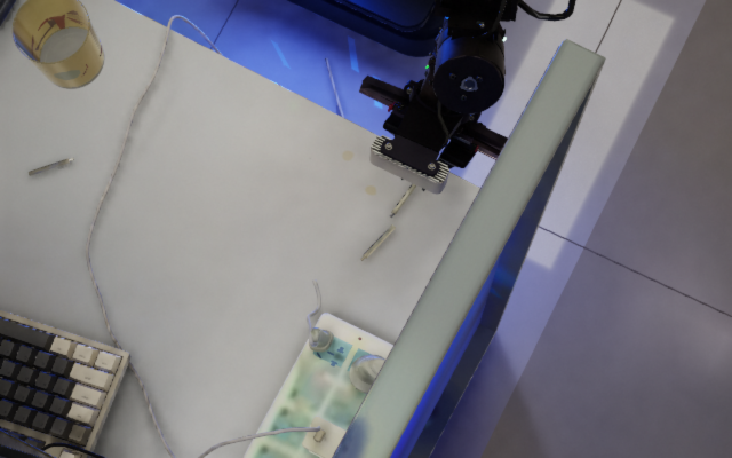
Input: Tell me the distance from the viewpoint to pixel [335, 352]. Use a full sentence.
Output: The depth of pixel [335, 352] is 4.1 feet.
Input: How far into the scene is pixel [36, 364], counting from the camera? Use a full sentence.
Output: In camera coordinates, pixel [36, 364] has a depth of 4.1 feet.
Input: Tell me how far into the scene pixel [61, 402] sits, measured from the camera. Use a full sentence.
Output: Relative to the camera, pixel [61, 402] sits at a depth of 4.1 feet.
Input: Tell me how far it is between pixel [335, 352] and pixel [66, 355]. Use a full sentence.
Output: In the real scene, pixel [335, 352] and pixel [66, 355] are separated by 0.9 feet, point to point.
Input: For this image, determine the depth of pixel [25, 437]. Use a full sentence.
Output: The estimated depth of pixel [25, 437] from the camera is 4.1 feet.
